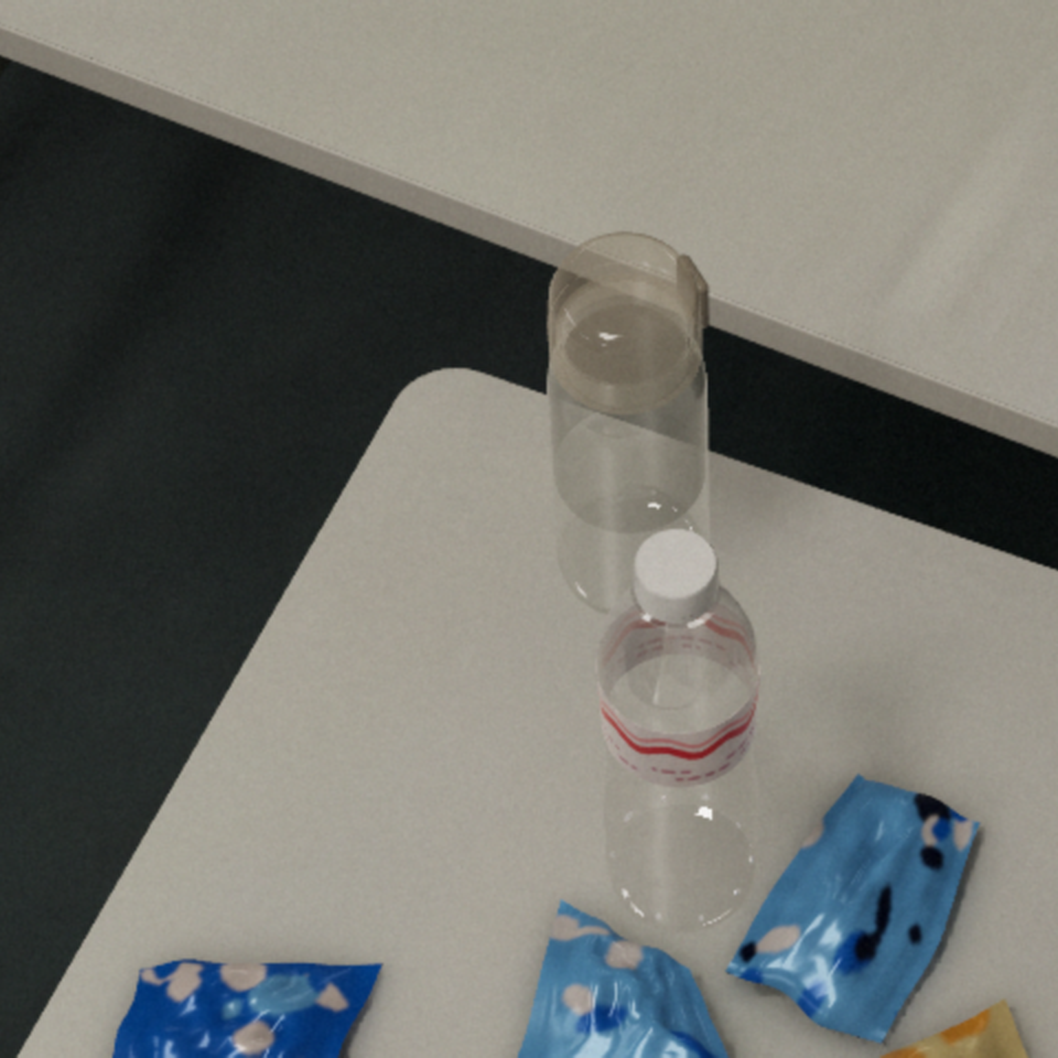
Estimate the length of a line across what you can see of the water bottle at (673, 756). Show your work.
Real size ≈ 5.6 cm
Edges: (606, 760), (753, 752)
Size in pixels = √((753 − 606)² + (760 − 752)²) = 147 px
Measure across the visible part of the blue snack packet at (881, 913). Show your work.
Real size ≈ 6.7 cm
Edges: (791, 862), (936, 945)
Size in pixels = √((936 − 791)² + (945 − 862)²) = 167 px
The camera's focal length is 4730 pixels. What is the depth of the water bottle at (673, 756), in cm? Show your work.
Depth = focal length × real size ÷ size in pixels = 4730 × 5.6 ÷ 147 = 180.2 cm
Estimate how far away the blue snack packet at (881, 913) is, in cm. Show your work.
Depth = focal length × real size ÷ size in pixels = 4730 × 6.7 ÷ 167 = 189.8 cm
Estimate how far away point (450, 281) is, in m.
2.991
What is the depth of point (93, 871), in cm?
276.9
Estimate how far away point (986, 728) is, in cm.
193.7
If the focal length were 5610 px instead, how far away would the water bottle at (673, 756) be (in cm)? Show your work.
Depth = focal length × real size ÷ size in pixels = 5610 × 5.6 ÷ 147 = 213.7 cm
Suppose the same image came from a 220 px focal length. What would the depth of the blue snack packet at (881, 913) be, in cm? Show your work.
Depth = focal length × real size ÷ size in pixels = 220 × 6.7 ÷ 167 = 8.8 cm
